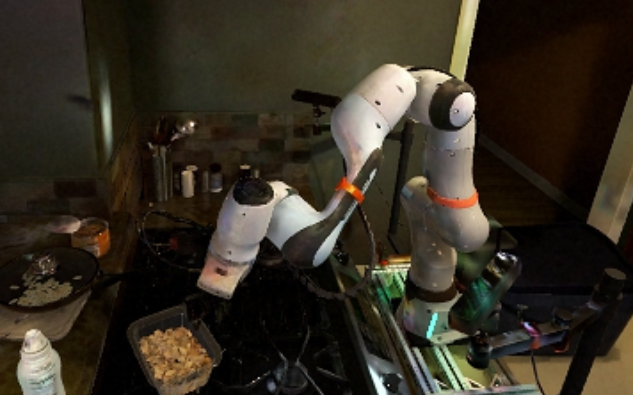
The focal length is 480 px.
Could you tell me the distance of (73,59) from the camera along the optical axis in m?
1.056

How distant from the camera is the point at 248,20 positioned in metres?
1.570

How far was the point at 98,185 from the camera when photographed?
1.200 meters

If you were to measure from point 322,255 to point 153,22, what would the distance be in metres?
1.089

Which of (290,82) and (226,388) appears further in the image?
(290,82)

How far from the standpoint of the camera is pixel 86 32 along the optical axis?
40.71 inches

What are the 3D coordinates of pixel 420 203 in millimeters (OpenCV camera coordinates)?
(250, 11, 1195)

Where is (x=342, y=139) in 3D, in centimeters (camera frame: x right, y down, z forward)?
(4.6, -10.9, 89.2)

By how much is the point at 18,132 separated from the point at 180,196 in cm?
67.6

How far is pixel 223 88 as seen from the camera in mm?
1666

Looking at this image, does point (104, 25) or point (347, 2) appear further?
point (347, 2)

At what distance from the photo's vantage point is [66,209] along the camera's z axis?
121.4cm

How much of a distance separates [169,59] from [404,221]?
1161mm

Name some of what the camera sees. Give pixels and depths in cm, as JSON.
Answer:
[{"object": "can lid", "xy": [63, 223], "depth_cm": 110.8}, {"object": "black stove grate", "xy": [219, 331], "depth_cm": 114.5}]

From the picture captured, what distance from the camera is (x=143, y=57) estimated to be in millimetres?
1562

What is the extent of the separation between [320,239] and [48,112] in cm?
74.6

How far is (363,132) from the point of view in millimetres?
880
